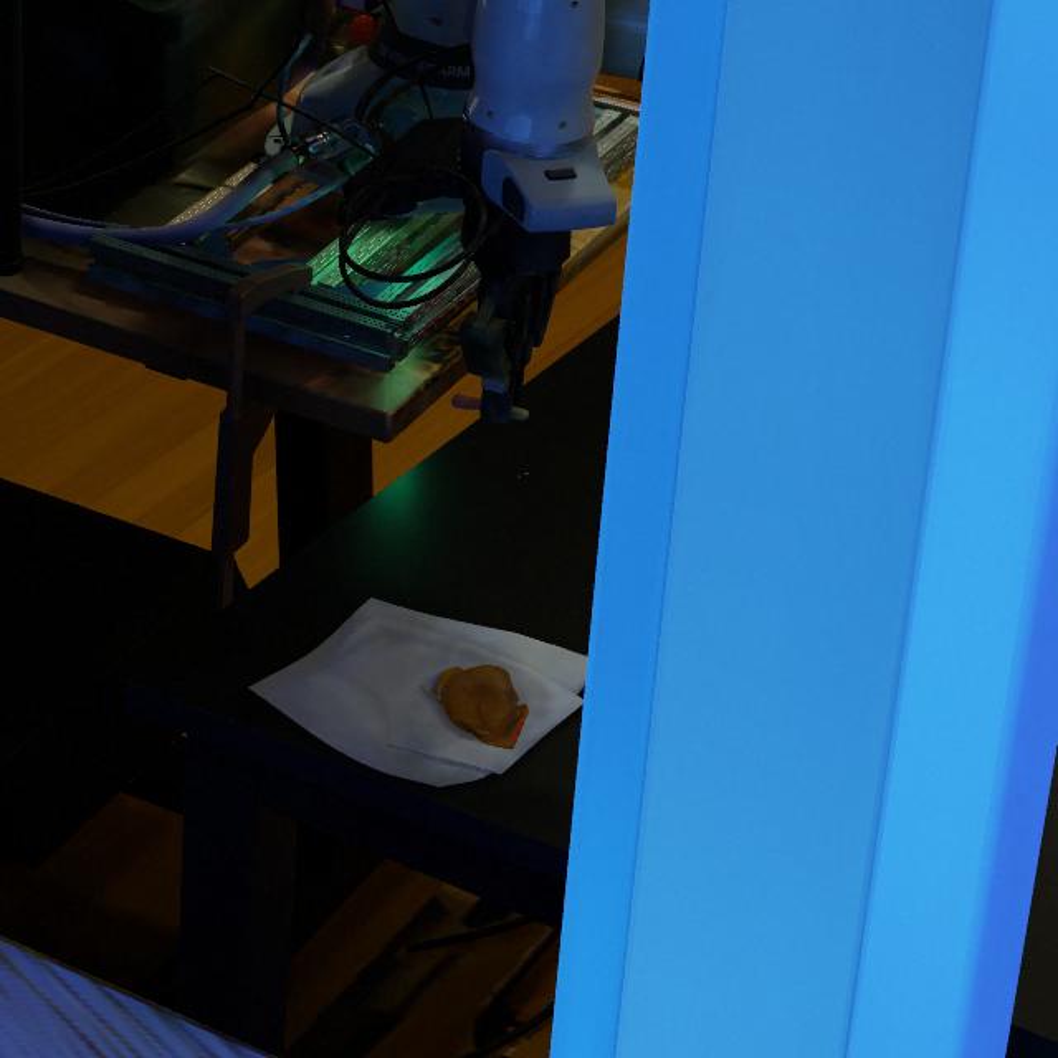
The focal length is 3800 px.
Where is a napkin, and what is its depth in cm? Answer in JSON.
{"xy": [366, 688], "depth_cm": 265.3}
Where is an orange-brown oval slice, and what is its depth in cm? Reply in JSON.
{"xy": [495, 714], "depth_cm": 261.7}
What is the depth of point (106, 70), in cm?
322.0
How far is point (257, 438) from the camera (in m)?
3.006
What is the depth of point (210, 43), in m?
3.201
